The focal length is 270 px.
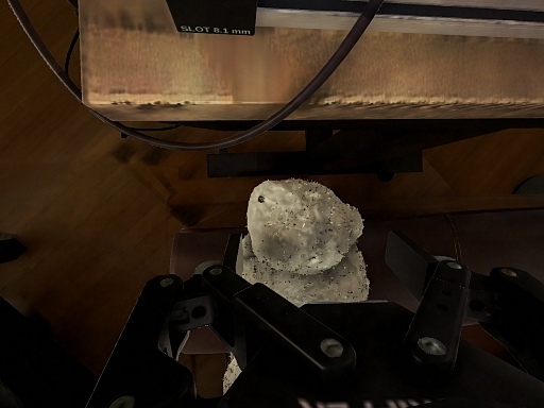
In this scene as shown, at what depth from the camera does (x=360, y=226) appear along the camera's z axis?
17.6cm

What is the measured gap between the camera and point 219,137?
851mm

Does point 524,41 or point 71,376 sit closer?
point 524,41

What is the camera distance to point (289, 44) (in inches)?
5.46

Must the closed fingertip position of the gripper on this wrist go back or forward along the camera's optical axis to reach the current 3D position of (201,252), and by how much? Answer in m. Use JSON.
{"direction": "forward", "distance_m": 0.049}

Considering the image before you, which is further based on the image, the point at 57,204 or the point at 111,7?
the point at 57,204

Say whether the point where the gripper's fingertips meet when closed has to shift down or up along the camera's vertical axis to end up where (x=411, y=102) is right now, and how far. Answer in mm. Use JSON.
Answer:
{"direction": "up", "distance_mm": 76}

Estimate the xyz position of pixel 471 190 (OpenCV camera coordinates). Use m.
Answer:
(0.696, -0.046, 0.945)

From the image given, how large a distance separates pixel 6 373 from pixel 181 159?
2.166ft

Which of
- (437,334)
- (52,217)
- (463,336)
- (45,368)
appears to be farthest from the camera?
(52,217)

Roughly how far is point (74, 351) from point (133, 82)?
3.347ft

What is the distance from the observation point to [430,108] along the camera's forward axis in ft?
0.52

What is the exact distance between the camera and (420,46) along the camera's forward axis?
14.7 cm

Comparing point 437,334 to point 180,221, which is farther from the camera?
point 180,221

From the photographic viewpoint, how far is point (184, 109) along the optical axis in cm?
14.3

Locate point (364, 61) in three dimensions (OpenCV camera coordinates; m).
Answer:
(0.049, -0.076, 0.143)

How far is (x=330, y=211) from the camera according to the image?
5.61 inches

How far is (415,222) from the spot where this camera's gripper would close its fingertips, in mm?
127

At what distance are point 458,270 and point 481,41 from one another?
0.429 feet

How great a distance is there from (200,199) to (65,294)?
1.638 ft

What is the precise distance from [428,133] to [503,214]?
104 millimetres

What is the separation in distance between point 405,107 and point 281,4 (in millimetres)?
86

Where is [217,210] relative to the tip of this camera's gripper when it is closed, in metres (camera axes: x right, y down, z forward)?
(-0.199, 0.001, 0.686)

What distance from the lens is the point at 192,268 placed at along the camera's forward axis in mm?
216

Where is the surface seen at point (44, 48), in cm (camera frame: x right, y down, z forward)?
(-13.4, -9.1, 15.9)

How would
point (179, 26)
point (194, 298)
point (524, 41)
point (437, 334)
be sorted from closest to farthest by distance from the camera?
point (437, 334)
point (194, 298)
point (179, 26)
point (524, 41)

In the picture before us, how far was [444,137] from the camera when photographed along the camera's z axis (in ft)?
1.03
